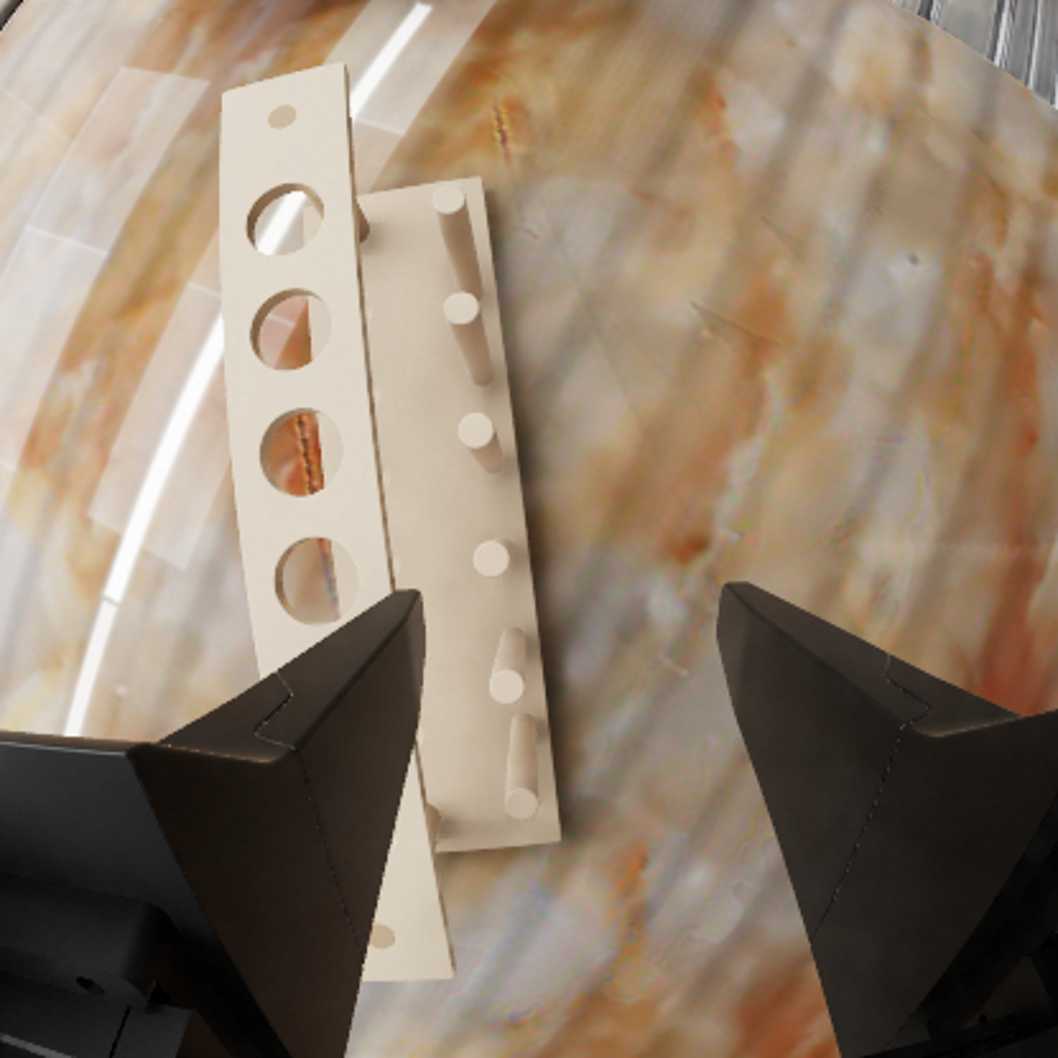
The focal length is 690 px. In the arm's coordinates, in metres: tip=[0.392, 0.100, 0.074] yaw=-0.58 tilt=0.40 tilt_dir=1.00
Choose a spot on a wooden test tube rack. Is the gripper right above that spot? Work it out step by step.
Wooden test tube rack: at (424, 319)
Going straight down, the gripper lands at: (549, 572)
Error right in the picture ≈ -0.039 m
Error up in the picture ≈ 0.085 m
Picture right, in the arm's axes = (cos(yaw), sin(yaw)) = (cos(-0.58), sin(-0.58)) = (0.836, -0.548)
Picture up, in the arm's axes = (-sin(yaw), cos(yaw)) = (0.548, 0.836)
Move = error right * picture right + error up * picture up = -0.039 * (0.836, -0.548) + 0.085 * (0.548, 0.836) = (0.014, 0.092) m
Goal = tip + move = (0.392, 0.100) + (0.014, 0.092) = (0.406, 0.192) m
Distance to move = sqrt(0.014^2 + 0.092^2) = 0.093 m
Lined up (within 0.02 m)? 0.093 >= 0.02, so no
